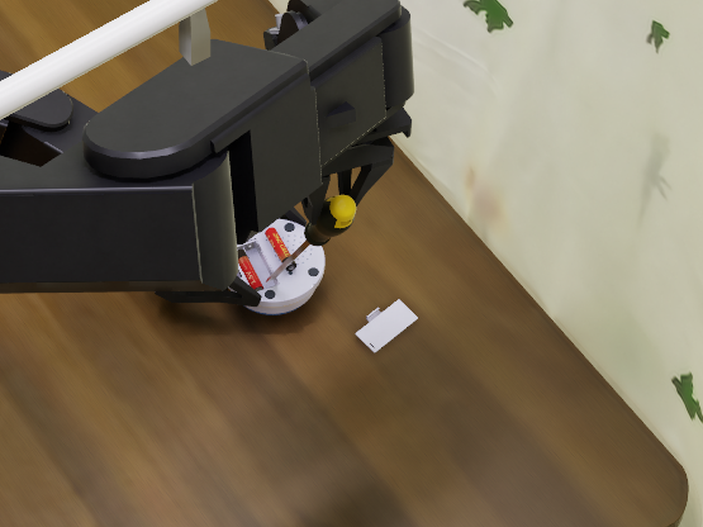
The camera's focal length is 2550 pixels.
nearer the camera, the surface at column 442, row 431 or the surface at column 177, row 104 ... the surface at column 177, row 104
nearer the camera, the surface at column 376, row 95 or the white battery cover at column 395, row 317 ... the surface at column 376, row 95
nearer the camera, the surface at column 34, row 79 or the surface at column 345, row 437 ... the surface at column 34, row 79
the surface at column 33, row 345 observed depth ... 2.1 m
the surface at column 640, row 522 observed depth ... 2.1 m
estimated 3D distance, the surface at column 640, row 522 to the white battery cover at column 395, row 317 ... 0.3 m
